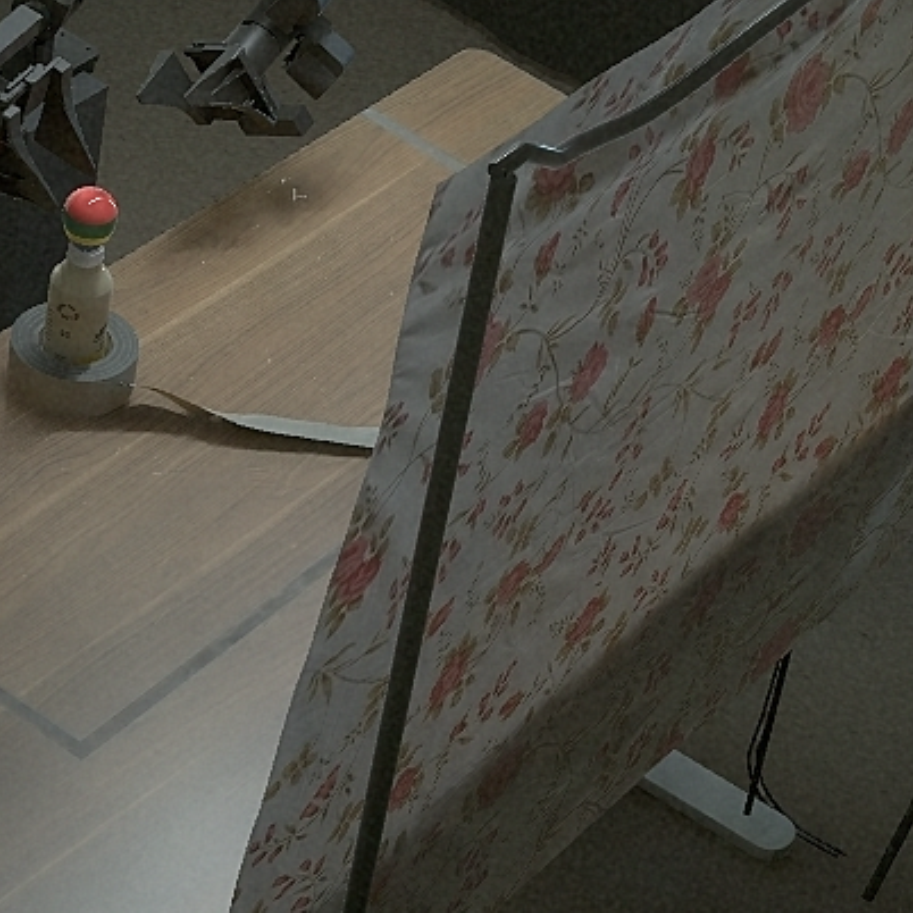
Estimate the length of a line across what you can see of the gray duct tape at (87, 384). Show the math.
Physical span ≈ 13.4 cm
Edge pixels: (9, 353), (135, 371)
Span in the image = √((135 − 9)² + (371 − 353)²) = 127 px
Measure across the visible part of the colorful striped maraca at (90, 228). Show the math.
Physical span ≈ 6.8 cm
Edge pixels: (90, 186), (90, 252)
Span in the image = 252 − 186 = 66 px
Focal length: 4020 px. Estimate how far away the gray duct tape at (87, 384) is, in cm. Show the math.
Depth = focal length × physical span ÷ span in the image = 4020 × 13.4 ÷ 127 = 424.2 cm
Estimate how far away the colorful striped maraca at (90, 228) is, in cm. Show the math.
Depth = focal length × physical span ÷ span in the image = 4020 × 6.8 ÷ 66 = 414.2 cm
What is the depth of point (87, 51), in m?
4.709
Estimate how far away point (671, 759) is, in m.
5.159
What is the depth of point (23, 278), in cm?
474.8
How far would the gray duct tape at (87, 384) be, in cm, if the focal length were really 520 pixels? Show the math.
Depth = focal length × physical span ÷ span in the image = 520 × 13.4 ÷ 127 = 54.9 cm
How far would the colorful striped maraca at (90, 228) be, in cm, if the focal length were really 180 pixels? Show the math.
Depth = focal length × physical span ÷ span in the image = 180 × 6.8 ÷ 66 = 18.5 cm
